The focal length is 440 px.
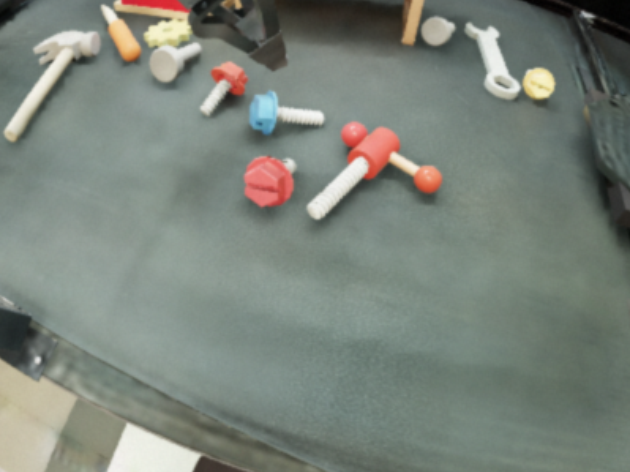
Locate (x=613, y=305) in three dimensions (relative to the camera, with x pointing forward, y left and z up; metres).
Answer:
(0.264, -0.214, -0.052)

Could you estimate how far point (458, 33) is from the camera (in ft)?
1.602

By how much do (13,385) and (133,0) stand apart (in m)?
0.708

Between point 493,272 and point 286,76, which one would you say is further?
point 286,76

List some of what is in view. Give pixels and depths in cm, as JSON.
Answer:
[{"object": "blue headed toy screw", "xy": [267, 116], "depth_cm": 32.1}, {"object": "orange handled screwdriver", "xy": [123, 46], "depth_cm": 38.8}, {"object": "hammer", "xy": [63, 48], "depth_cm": 38.5}, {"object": "red headed screw", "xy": [270, 180], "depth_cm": 27.5}]

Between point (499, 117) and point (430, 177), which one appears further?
point (499, 117)

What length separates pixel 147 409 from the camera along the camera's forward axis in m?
0.213

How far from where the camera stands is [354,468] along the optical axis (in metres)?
0.201

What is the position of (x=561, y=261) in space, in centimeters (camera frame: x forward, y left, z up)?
(28.6, -17.9, -2.0)

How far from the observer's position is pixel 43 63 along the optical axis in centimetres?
40.0

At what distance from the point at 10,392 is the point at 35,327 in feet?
2.131

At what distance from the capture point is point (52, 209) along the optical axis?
0.287m

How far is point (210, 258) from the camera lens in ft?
0.892

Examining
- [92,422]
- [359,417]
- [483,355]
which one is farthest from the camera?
[92,422]

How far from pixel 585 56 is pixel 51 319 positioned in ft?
2.241

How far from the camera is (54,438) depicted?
63.6cm

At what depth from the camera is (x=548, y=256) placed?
11.33 inches

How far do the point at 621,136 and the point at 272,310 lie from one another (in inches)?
13.48
